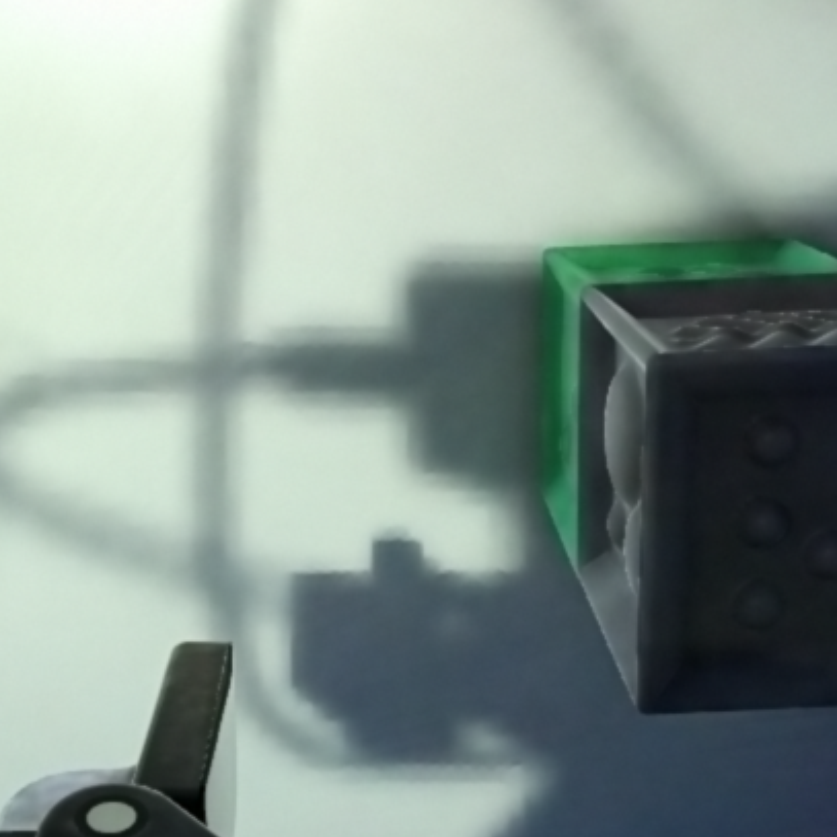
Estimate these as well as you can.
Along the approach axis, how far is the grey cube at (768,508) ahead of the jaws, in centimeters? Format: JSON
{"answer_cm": 1.9}
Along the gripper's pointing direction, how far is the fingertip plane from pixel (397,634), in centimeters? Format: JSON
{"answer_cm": 12.6}
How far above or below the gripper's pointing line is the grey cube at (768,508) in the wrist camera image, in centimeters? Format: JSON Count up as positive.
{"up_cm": 1.6}
